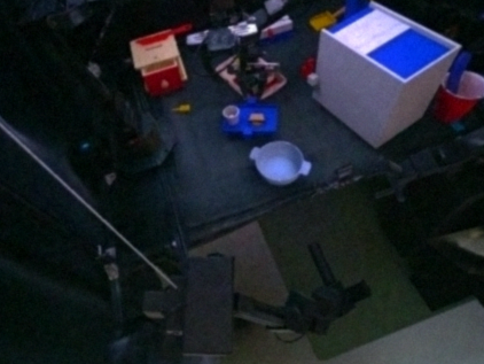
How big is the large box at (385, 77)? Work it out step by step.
True span ≈ 31.4 cm
Edge pixels: (320, 38), (428, 103)
Span in pixels = √((428 − 320)² + (103 − 38)²) = 126 px
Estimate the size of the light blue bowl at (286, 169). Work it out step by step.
True span ≈ 12.3 cm
Edge pixels: (258, 172), (300, 151)
Span in pixels = √((300 − 258)² + (172 − 151)²) = 47 px
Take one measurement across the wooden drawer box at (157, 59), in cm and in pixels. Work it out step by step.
True span ≈ 14.8 cm
Edge pixels: (134, 64), (179, 56)
Span in pixels = √((179 − 134)² + (64 − 56)²) = 46 px
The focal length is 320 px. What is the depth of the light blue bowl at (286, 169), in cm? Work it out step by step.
Distance from the camera = focal length × true span / span in pixels = 320 × 12.3 / 47 = 83.7 cm
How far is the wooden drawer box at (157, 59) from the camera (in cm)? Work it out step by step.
Distance from the camera = focal length × true span / span in pixels = 320 × 14.8 / 46 = 103.0 cm
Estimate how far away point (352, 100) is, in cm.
81.4
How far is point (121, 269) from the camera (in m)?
0.78
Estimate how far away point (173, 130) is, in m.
0.97
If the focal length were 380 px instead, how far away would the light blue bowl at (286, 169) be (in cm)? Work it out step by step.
Distance from the camera = focal length × true span / span in pixels = 380 × 12.3 / 47 = 99.4 cm
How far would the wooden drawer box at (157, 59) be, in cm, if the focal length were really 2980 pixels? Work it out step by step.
Distance from the camera = focal length × true span / span in pixels = 2980 × 14.8 / 46 = 958.8 cm
